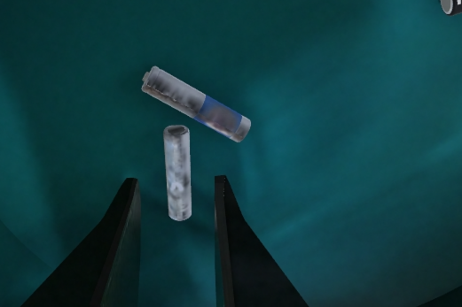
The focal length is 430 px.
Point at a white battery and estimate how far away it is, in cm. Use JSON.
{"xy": [174, 156], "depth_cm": 17.0}
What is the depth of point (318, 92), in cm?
16.7
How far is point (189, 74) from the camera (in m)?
0.161
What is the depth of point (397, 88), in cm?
16.7
